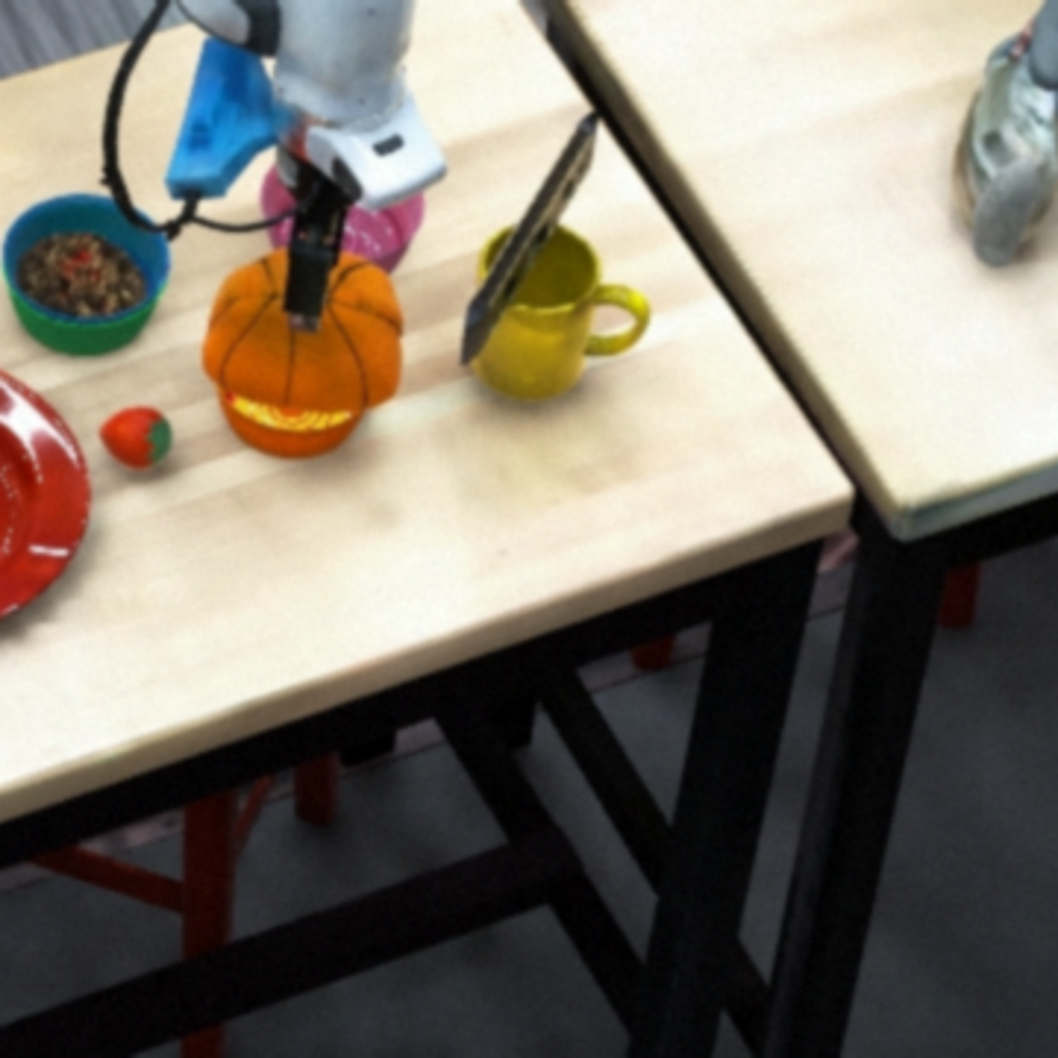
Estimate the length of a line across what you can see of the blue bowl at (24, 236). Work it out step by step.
True span ≈ 11.8 cm
Edges: (3, 260), (169, 260)
Apparent span = 169 − 3 = 166 px
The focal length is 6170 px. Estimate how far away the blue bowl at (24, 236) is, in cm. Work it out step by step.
Distance from the camera = focal length × true span ÷ apparent span = 6170 × 11.8 ÷ 166 = 438.6 cm
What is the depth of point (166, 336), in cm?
441.3
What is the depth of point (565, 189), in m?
4.377
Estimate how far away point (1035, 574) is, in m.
5.568
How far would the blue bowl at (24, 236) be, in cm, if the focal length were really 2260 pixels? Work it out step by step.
Distance from the camera = focal length × true span ÷ apparent span = 2260 × 11.8 ÷ 166 = 160.7 cm
